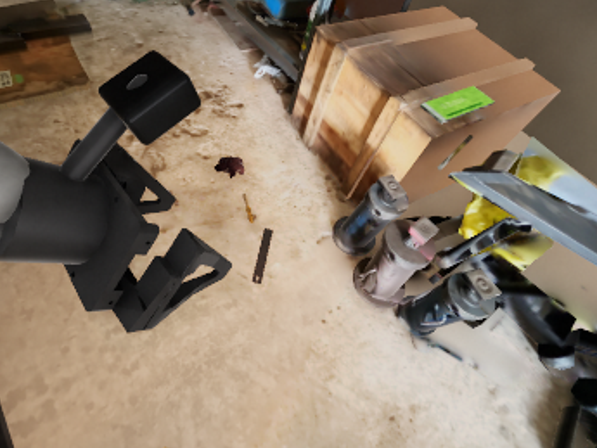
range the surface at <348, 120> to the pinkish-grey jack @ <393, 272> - 490 millimeters
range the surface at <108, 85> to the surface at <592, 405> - 1286 millimeters
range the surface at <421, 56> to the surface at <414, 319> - 785 millimeters
